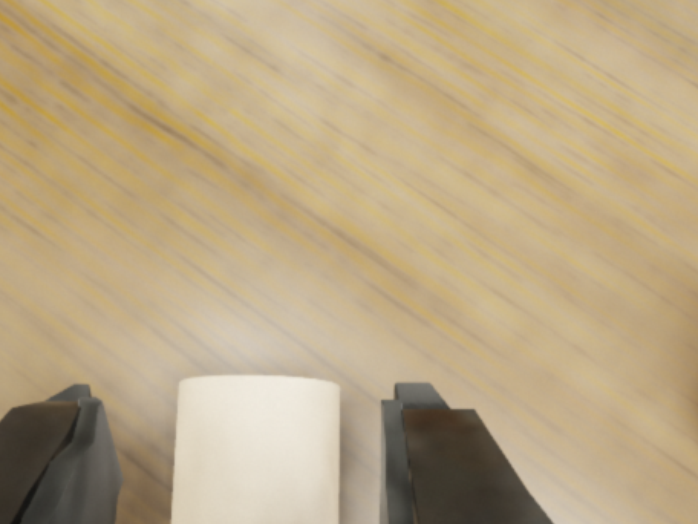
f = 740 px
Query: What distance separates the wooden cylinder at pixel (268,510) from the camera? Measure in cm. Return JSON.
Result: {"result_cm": 11.8}
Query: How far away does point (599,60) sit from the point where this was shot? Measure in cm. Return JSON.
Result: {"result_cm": 17.5}
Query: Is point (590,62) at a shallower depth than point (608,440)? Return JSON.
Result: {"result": false}
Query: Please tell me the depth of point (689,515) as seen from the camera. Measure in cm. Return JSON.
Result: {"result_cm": 14.8}
